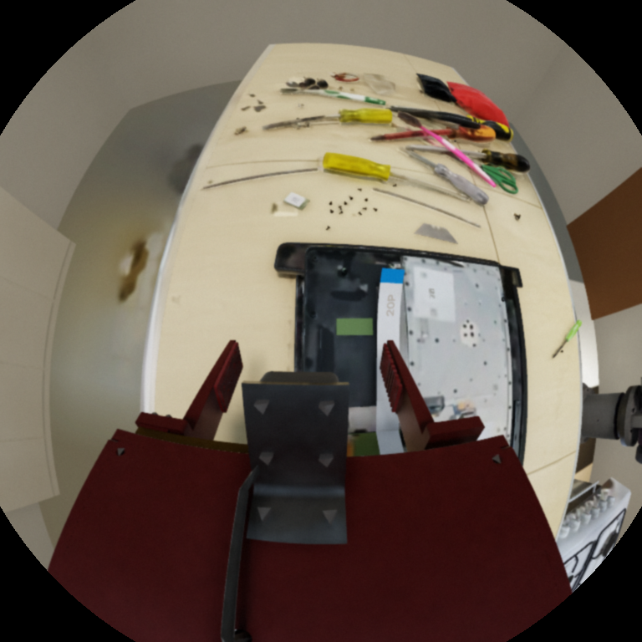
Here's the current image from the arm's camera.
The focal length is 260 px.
tcp to the surface at column 315, row 313 along the approach axis, how far
[A] 10 cm
[B] 5 cm
=> [B] 5 cm
Along the gripper's forward direction, how far do the fingertips have left to the black brown screwdriver at column 511, row 164?
[A] 24 cm
[B] 38 cm
=> [A] 24 cm
Are my fingertips within 16 cm of the pink toothbrush at column 412, row 119?
[A] Yes
[B] No
=> [B] No
In the direction the gripper is pointing, how far off is the yellow screwdriver at column 360, row 167?
[A] 18 cm
[B] 26 cm
[C] 56 cm
[D] 38 cm
=> [A] 18 cm
On which side, left or right, of the fingers is the black brown screwdriver at column 511, row 164?
[A] left
[B] right
=> [B] right
the move, not forward, that aims the claw at the grey handled screwdriver at column 476, row 191?
[A] right 21 cm; up 12 cm
[B] right 21 cm; down 12 cm
[C] left 21 cm; down 12 cm
[D] left 21 cm; up 12 cm
=> [A] right 21 cm; up 12 cm
Tell me whether the jaws would still fall short of the grey handled screwdriver at column 476, row 191 once pushed 40 cm along their axis.
[A] No
[B] Yes
=> [A] No
What's the lateral misalignment of the red handled screwdriver at column 451, row 134 relative to the jaws?
[A] left 22 cm
[B] right 22 cm
=> [B] right 22 cm
